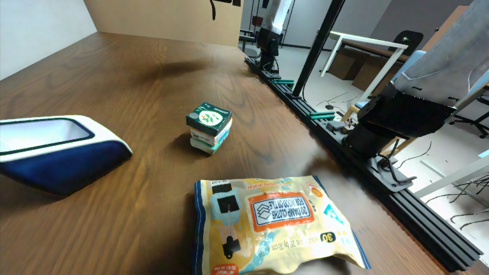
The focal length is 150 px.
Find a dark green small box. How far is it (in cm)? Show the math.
Pixel: (209, 123)
Edges: (192, 111), (225, 125)
Apparent size = sqrt((225 - 192)^2 + (125 - 111)^2) = 36 px
True size ≈ 6.4 cm
Depth = focal length * true size / apparent size = 150 * 6.4 / 36 = 26.7 cm
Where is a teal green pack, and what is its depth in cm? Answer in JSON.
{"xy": [208, 149], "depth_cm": 27.3}
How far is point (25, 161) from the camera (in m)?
0.147
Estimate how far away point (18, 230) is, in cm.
16.6
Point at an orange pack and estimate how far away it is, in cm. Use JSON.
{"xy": [196, 133], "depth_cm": 26.6}
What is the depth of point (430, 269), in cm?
20.0
